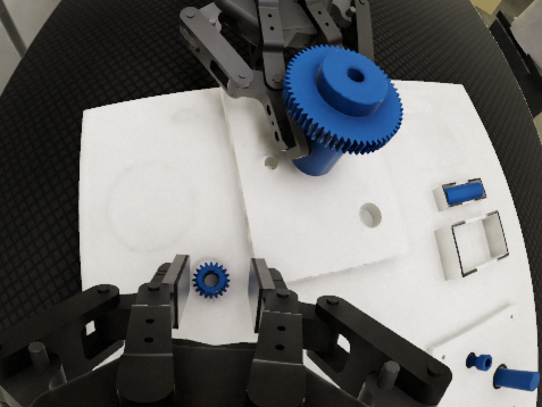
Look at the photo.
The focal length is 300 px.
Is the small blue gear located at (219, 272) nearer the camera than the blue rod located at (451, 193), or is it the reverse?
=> the small blue gear
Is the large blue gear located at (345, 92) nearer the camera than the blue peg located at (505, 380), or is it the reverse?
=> the large blue gear
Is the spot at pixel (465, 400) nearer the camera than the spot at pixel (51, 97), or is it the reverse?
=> the spot at pixel (465, 400)
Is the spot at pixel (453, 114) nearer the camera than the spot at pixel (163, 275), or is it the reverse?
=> the spot at pixel (163, 275)
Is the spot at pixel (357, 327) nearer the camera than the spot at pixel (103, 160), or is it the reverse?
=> the spot at pixel (357, 327)
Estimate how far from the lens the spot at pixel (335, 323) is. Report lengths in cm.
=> 9.7 cm
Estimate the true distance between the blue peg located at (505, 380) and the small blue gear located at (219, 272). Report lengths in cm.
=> 24.7 cm
